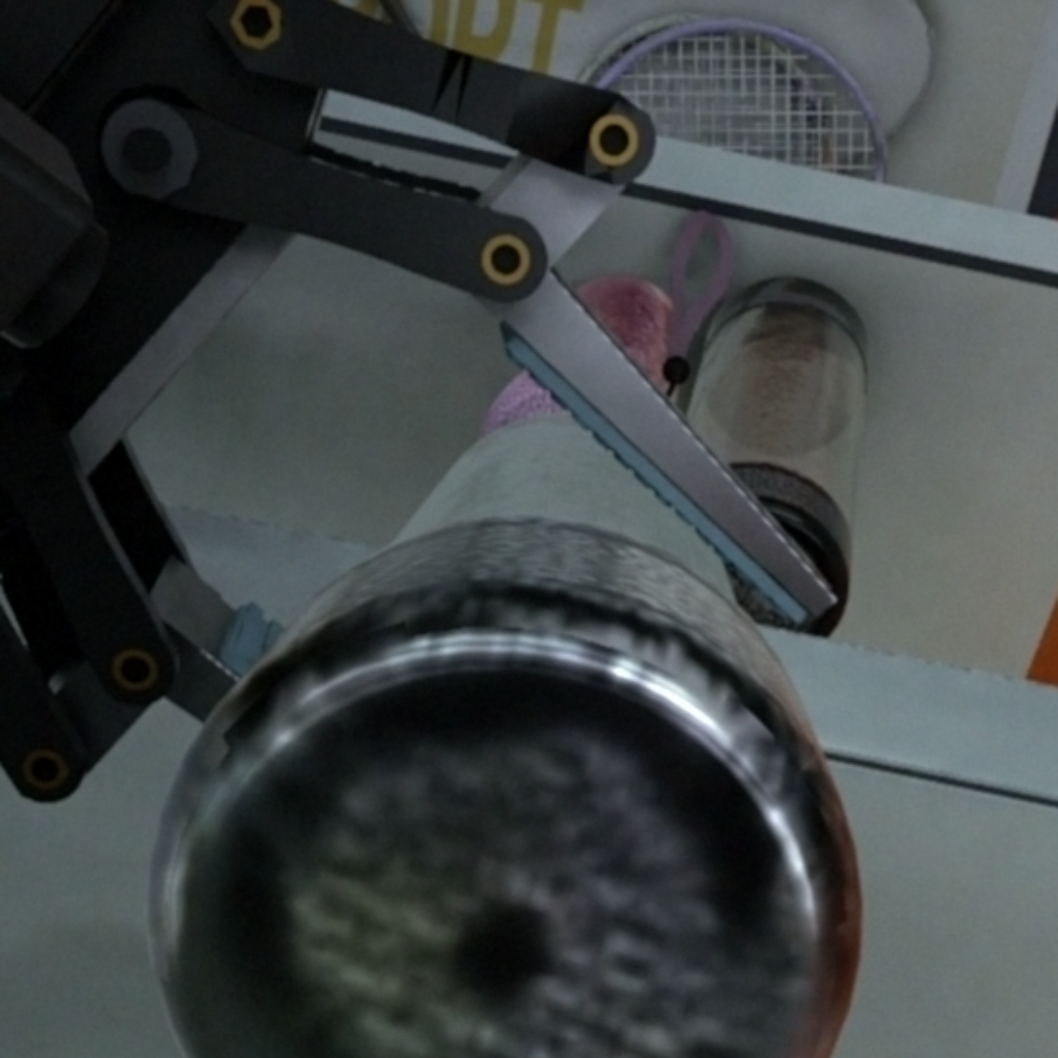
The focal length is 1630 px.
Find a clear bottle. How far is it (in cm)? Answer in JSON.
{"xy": [763, 348], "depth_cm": 65.7}
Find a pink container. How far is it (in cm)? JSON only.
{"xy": [641, 315], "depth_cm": 69.2}
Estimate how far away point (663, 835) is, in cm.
13.5
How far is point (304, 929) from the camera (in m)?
0.138
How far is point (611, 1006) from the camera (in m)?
0.140
